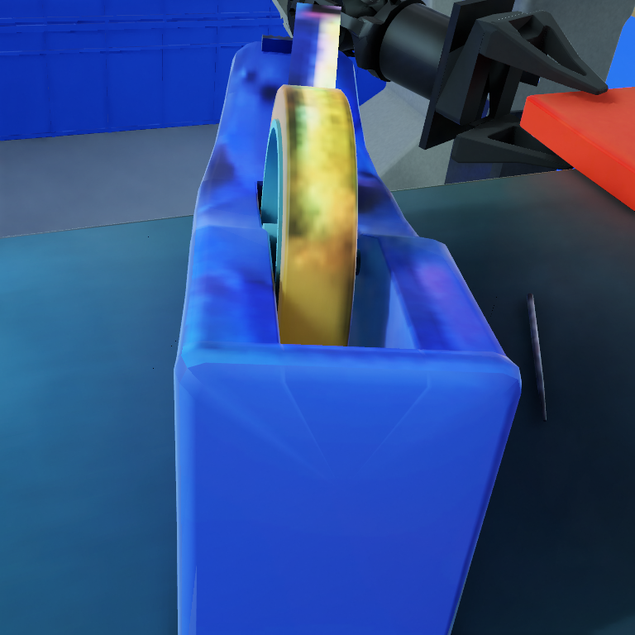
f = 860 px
Q: Please verify whether the lens is less than 180 mm from the thin rod @ [537, 352].
A: No
Q: By how much does the camera's distance to pixel [68, 197] exceed its distance to pixel [249, 332], in millimetres?
A: 1851 mm
Q: How far is it from pixel [330, 336] over to the thin rod @ [537, 352], in millimetres?
A: 162 mm
Q: Of the two, pixel [150, 39] and pixel [144, 409], which one is farther back?
A: Pixel [150, 39]
